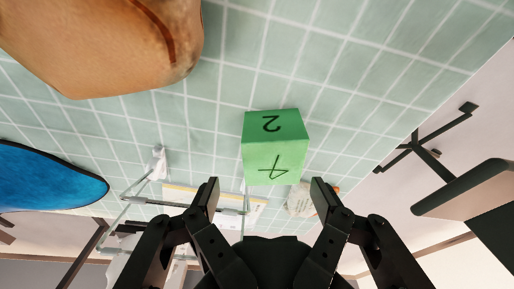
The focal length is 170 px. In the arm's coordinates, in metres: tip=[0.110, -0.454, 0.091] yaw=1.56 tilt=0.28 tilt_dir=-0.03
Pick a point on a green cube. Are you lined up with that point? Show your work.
Green cube: pixel (269, 162)
Spot straight below the gripper: (264, 161)
Offset right in the image ≈ 0.006 m
Offset up in the image ≈ -0.001 m
Image right, in the arm's axes = (cos(yaw), sin(yaw)) = (cos(1.56), sin(1.56)) = (0.011, 1.000)
Image up, in the arm's axes = (-sin(yaw), cos(yaw)) = (-1.000, 0.011)
Move = offset right × image right + offset up × image up = 0.006 × (0.011, 1.000) + (-0.001) × (-1.000, 0.011) = (0.001, 0.006) m
Target = tip + move = (0.110, -0.454) + (0.001, 0.006) = (0.111, -0.448) m
Length of the move = √(0.001² + 0.006²) = 0.006 m
Lined up (within 0.02 m)? 0.006 < 0.02, so yes
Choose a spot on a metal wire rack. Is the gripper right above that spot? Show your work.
Metal wire rack: pixel (156, 172)
Spot straight below the gripper: (264, 161)
Offset right in the image ≈ -0.153 m
Offset up in the image ≈ -0.058 m
Image right, in the arm's axes = (cos(yaw), sin(yaw)) = (cos(1.56), sin(1.56)) = (0.011, 1.000)
Image up, in the arm's axes = (-sin(yaw), cos(yaw)) = (-1.000, 0.011)
Move = offset right × image right + offset up × image up = -0.153 × (0.011, 1.000) + (-0.058) × (-1.000, 0.011) = (0.056, -0.154) m
Target = tip + move = (0.110, -0.454) + (0.056, -0.154) = (0.166, -0.608) m
Length of the move = √(0.056² + (-0.154)²) = 0.164 m
Lined up (within 0.02 m)? 0.164 ≥ 0.02, so no
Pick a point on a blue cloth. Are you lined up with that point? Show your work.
Blue cloth: pixel (40, 174)
Spot straight below the gripper: (264, 161)
Offset right in the image ≈ -0.345 m
Offset up in the image ≈ -0.074 m
Image right, in the arm's axes = (cos(yaw), sin(yaw)) = (cos(1.56), sin(1.56)) = (0.011, 1.000)
Image up, in the arm's axes = (-sin(yaw), cos(yaw)) = (-1.000, 0.011)
Move = offset right × image right + offset up × image up = -0.345 × (0.011, 1.000) + (-0.074) × (-1.000, 0.011) = (0.070, -0.346) m
Target = tip + move = (0.110, -0.454) + (0.070, -0.346) = (0.180, -0.800) m
Length of the move = √(0.070² + (-0.346)²) = 0.353 m
Lined up (within 0.02 m)? 0.353 ≥ 0.02, so no
